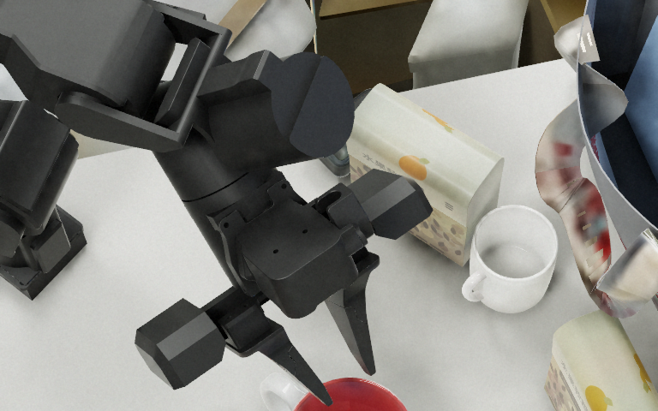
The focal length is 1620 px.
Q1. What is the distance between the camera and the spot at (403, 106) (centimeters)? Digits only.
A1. 110.4

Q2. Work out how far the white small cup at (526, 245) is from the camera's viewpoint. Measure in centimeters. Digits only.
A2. 117.2

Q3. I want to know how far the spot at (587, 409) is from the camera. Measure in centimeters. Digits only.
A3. 102.9

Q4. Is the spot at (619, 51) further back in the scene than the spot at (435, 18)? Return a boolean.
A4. false

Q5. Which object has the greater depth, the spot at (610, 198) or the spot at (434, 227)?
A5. spot at (434, 227)

